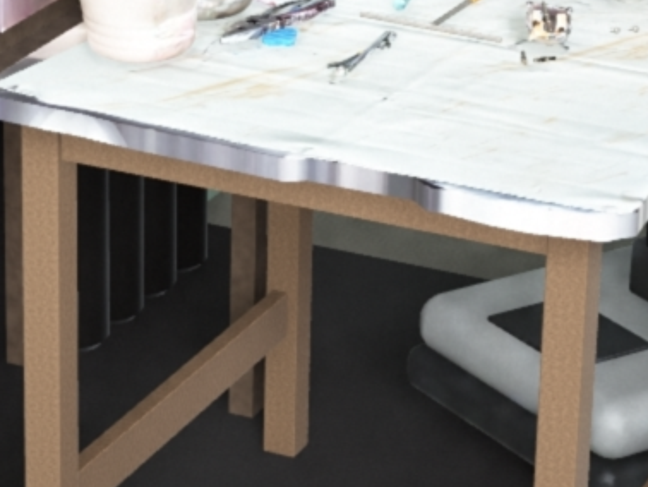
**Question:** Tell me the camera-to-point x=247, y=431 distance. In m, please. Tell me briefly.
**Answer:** Point x=247, y=431 appears at a camera distance of 4.80 meters.

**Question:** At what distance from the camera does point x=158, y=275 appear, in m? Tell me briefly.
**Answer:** Point x=158, y=275 is at a depth of 5.21 meters.

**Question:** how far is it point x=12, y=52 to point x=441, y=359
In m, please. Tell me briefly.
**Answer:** Point x=441, y=359 lies at a distance from point x=12, y=52 of about 1.08 meters.

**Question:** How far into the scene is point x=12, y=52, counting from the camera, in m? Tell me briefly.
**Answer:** The distance between the lens and point x=12, y=52 is 3.92 meters.

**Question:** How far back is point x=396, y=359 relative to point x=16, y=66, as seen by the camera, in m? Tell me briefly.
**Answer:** Seen from the camera, point x=396, y=359 lies further off than point x=16, y=66 by about 1.17 meters.

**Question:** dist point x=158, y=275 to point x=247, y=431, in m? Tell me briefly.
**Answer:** Taking depth into account, point x=158, y=275 and point x=247, y=431 are 0.49 meters apart.

